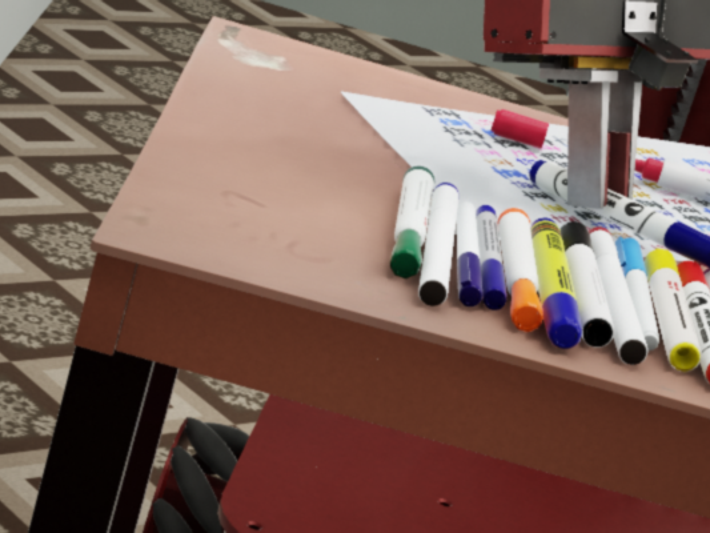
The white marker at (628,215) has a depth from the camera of 1261 mm.
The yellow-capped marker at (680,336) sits 1112 mm from the camera.
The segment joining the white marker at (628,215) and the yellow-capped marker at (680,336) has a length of 161 mm.
